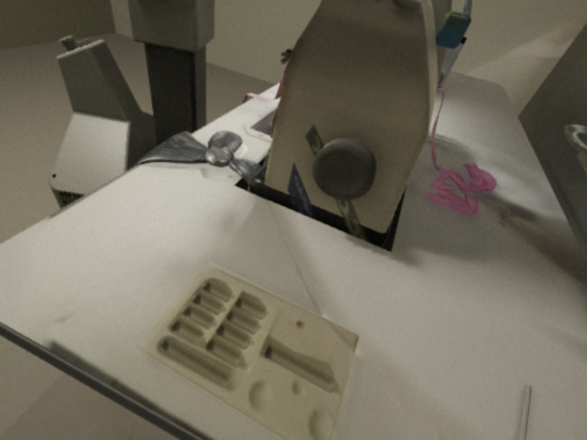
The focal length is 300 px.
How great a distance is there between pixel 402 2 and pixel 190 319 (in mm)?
332

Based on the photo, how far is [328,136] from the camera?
31.1 centimetres

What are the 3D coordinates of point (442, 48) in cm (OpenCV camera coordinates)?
(18.7, -21.6, 38.4)

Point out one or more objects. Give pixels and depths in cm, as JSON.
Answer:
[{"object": "beige accessory tray", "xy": [257, 342], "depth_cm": 23.2}, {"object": "hand wheel", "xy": [341, 179], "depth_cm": 29.7}]

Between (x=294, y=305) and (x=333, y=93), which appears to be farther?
(x=333, y=93)

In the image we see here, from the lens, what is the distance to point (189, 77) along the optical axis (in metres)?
0.733

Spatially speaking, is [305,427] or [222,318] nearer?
[305,427]

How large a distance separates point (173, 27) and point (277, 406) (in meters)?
0.753

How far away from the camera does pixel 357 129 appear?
0.976 ft

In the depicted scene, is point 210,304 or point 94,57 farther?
point 94,57

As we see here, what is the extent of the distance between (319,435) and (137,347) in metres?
0.140

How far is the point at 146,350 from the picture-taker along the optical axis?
0.693 feet

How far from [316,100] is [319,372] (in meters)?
0.245

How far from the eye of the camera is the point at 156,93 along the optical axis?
76.2cm

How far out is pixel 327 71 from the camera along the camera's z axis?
288 millimetres

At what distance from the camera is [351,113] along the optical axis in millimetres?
292

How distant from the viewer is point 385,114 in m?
0.284

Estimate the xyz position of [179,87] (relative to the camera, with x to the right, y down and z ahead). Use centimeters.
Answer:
(-29.6, -34.4, 74.9)
